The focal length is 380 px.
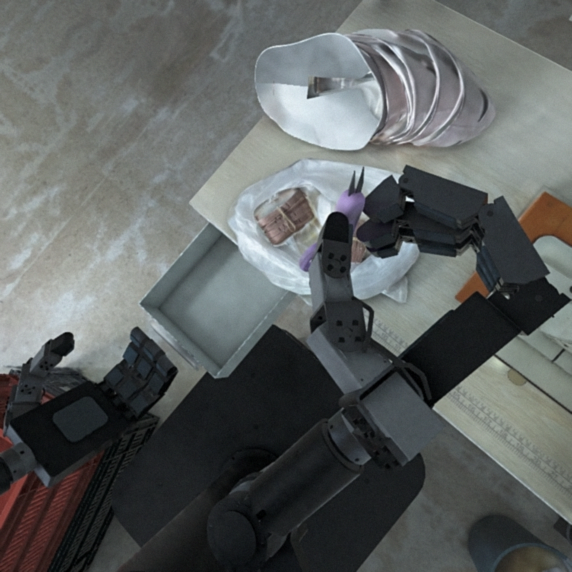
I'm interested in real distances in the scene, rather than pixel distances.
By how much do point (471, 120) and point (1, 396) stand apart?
4.089ft

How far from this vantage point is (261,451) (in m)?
0.927

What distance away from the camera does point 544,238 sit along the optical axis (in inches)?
21.10

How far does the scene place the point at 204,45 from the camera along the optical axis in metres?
1.691

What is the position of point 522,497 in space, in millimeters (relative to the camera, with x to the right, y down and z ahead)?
(727, 651, 1175)

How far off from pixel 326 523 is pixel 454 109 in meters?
0.884

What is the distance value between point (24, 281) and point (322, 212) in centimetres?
154.0

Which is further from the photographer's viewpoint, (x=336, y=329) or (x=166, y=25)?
(x=166, y=25)

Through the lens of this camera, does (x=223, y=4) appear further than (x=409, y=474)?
Yes

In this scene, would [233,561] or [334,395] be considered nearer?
[233,561]

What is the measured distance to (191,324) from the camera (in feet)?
2.417

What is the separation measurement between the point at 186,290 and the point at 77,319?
1.014m

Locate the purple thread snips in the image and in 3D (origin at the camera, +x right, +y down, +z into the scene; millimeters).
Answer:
[351,208], at (44, -52, 256)

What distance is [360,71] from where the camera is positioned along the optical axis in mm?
605

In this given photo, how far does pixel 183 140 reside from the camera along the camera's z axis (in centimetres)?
161.4

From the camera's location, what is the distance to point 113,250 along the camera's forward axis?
61.61 inches

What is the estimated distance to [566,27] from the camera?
144.4cm

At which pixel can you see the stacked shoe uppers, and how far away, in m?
(300, 115), 0.644 m

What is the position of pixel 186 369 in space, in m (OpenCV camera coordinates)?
(-0.369, 0.311, 1.420)
